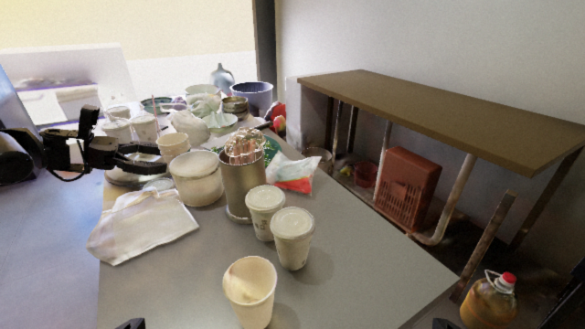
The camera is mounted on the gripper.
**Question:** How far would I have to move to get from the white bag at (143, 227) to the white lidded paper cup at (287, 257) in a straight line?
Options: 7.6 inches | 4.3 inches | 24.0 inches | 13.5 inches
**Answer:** 13.5 inches

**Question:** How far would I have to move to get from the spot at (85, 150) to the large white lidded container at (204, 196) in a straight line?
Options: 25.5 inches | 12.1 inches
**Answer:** 12.1 inches

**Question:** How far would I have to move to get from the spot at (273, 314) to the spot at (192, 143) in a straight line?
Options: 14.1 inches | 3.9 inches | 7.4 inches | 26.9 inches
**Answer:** 26.9 inches

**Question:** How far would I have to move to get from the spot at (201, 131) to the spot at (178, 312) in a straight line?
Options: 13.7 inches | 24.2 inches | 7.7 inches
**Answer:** 24.2 inches

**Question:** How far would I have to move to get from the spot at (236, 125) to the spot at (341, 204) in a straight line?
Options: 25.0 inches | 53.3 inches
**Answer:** 25.0 inches

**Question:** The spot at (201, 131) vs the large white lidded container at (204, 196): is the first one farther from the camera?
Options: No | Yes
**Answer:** Yes

